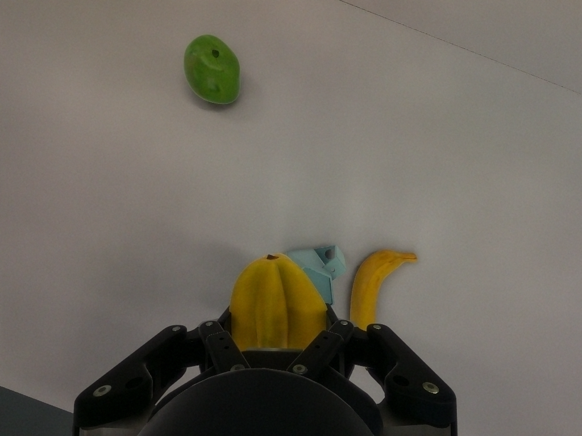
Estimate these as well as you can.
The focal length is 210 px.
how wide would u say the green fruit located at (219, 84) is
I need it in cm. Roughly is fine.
about 8 centimeters
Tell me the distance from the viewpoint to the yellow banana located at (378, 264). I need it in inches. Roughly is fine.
about 13 inches
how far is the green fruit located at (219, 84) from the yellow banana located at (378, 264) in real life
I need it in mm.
about 353 millimeters
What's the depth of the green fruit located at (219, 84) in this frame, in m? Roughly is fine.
about 0.30 meters
